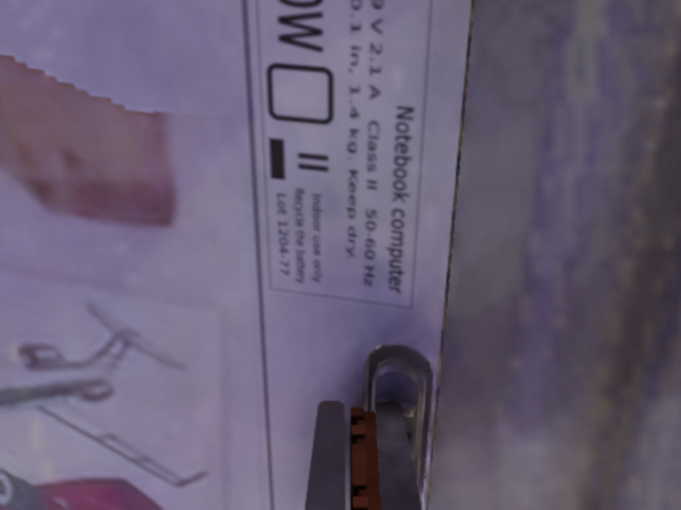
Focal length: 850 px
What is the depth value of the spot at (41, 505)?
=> approx. 17.1 cm
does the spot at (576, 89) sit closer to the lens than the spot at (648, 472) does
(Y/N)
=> Y
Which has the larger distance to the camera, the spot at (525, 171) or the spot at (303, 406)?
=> the spot at (303, 406)
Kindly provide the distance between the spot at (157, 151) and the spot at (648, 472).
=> approx. 8.3 cm
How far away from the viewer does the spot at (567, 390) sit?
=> approx. 11.8 cm
